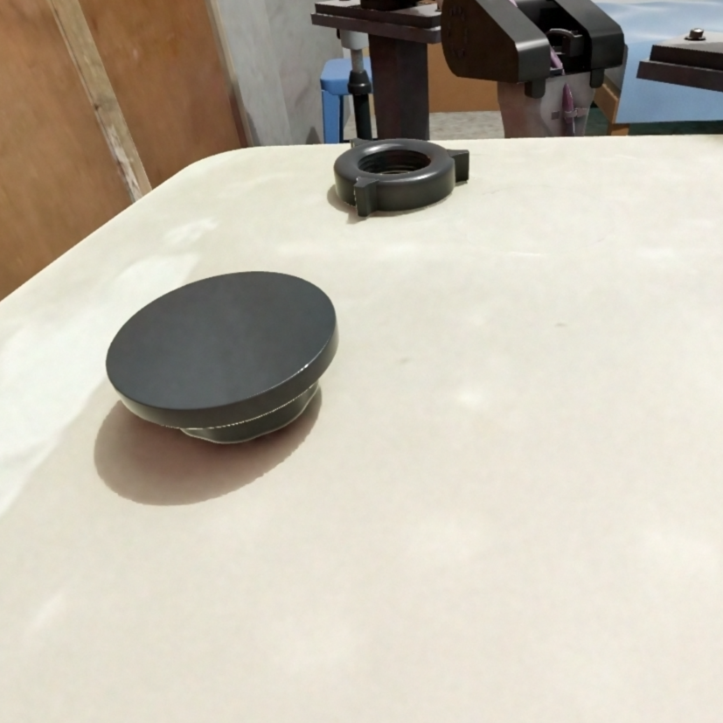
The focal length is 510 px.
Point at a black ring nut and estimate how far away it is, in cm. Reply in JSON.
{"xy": [449, 164], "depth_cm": 21.8}
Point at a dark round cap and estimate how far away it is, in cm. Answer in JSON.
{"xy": [206, 343], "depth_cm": 11.8}
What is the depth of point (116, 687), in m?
0.085
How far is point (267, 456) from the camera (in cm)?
12.0
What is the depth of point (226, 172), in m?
0.255
